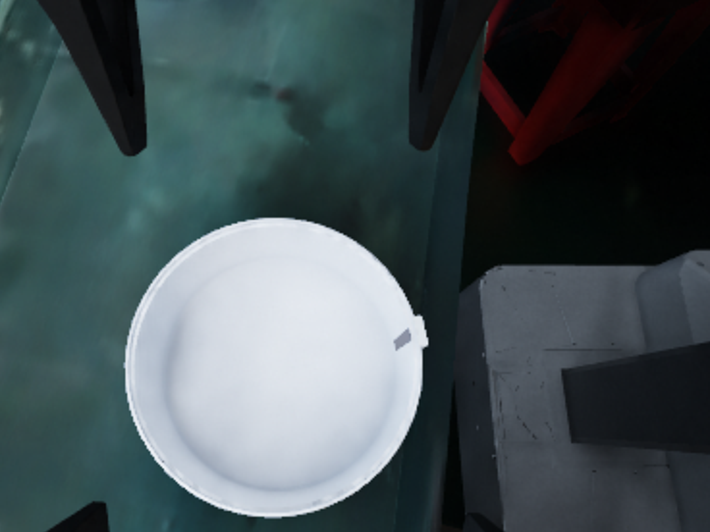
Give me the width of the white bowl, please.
0.17 m
